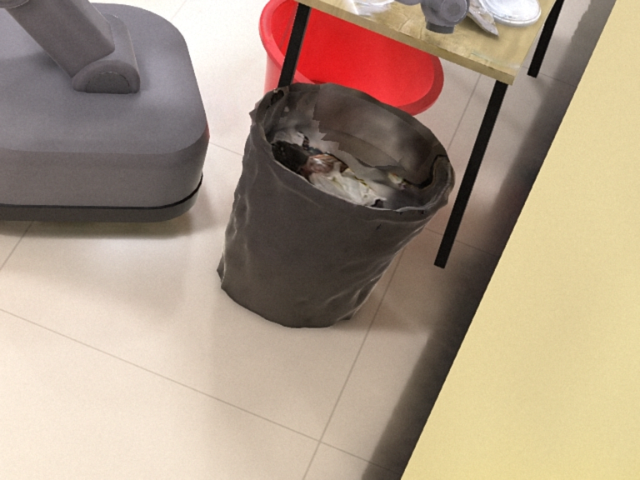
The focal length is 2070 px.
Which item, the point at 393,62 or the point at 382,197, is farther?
the point at 393,62

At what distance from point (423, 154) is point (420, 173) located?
0.147 feet

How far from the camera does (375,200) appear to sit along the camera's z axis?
14.812 ft

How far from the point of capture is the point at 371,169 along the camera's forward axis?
4.580 metres

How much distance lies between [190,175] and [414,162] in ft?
1.674

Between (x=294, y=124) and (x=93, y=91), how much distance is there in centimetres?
46.2

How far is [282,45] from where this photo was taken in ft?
16.836

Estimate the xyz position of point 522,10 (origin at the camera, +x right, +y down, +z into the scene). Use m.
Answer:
(0.442, -0.500, 4.505)

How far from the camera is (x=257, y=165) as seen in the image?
4394 mm

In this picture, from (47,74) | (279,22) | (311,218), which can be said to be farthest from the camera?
(279,22)

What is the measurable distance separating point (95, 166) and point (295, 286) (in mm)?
513

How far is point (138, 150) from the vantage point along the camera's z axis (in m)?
4.560

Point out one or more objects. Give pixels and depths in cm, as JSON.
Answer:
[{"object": "black trash bin", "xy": [322, 242], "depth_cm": 440.8}]

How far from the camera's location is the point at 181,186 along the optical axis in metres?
4.662

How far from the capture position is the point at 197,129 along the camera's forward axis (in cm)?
465.7

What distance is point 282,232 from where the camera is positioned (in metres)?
4.422

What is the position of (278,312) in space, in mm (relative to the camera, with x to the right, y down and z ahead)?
(-91, 160, 4587)
